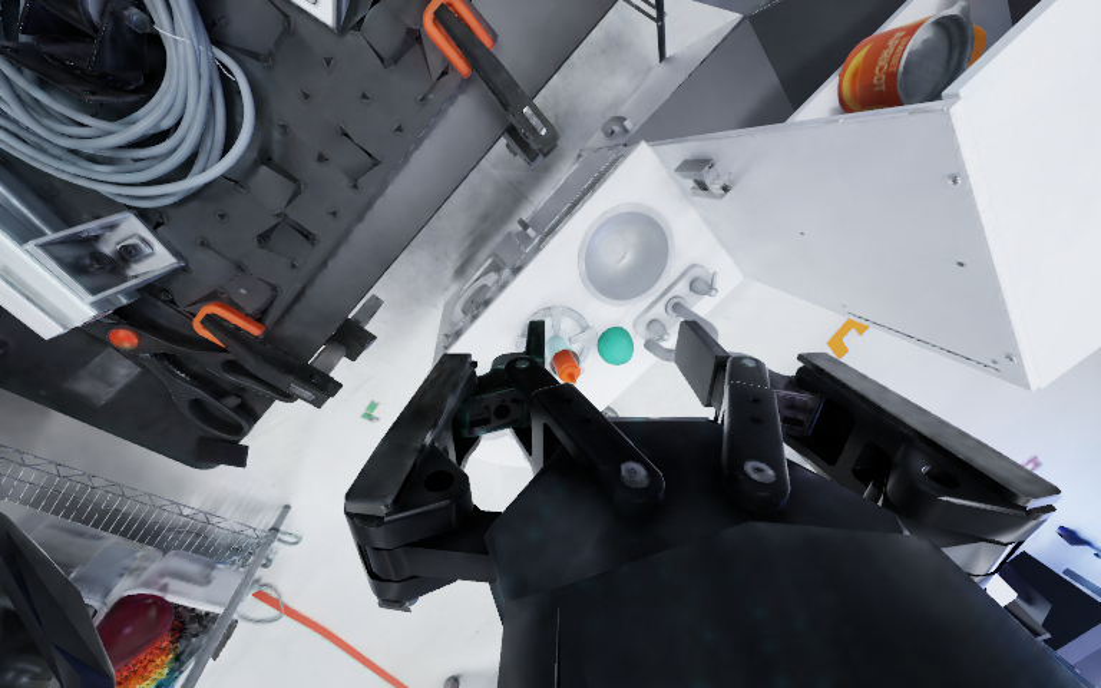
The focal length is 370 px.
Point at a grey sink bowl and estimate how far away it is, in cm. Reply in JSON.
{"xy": [627, 257], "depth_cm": 66.7}
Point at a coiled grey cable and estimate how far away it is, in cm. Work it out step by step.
Pixel: (198, 113)
Edge pixels: (17, 156), (241, 69)
Apparent size = √((241 − 17)² + (156 − 69)²) = 240 px
Actual size ≈ 14.3 cm
Distance from the camera = focal length × actual size / apparent size = 370 × 14.3 / 240 = 22.0 cm
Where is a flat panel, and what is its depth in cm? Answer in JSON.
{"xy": [654, 89], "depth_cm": 70.1}
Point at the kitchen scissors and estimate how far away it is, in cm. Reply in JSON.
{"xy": [144, 346], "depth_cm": 28.2}
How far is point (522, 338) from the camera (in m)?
0.600
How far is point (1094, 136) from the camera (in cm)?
22.8
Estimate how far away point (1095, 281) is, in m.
0.282
